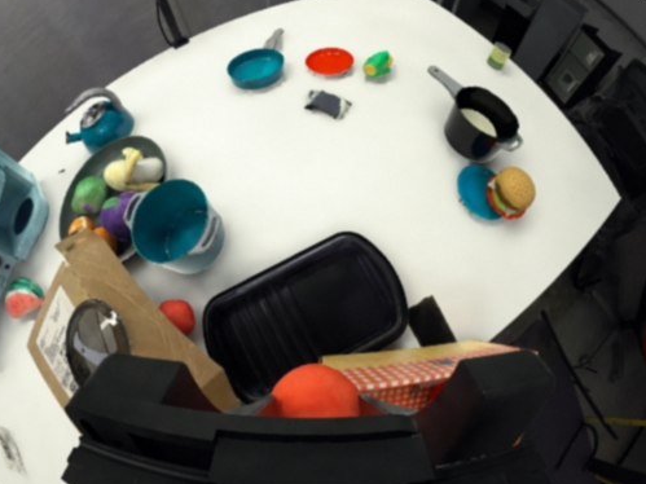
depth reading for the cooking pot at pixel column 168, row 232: 40.0 cm
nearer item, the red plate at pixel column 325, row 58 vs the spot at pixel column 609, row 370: the red plate at pixel column 325, row 58
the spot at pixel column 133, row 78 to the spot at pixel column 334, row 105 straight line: 52.0 cm
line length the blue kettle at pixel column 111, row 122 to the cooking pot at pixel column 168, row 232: 27.6 cm
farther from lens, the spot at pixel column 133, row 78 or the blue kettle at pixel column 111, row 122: the spot at pixel column 133, row 78
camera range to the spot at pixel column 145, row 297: 29.0 cm
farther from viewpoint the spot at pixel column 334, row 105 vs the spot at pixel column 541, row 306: the spot at pixel column 541, row 306
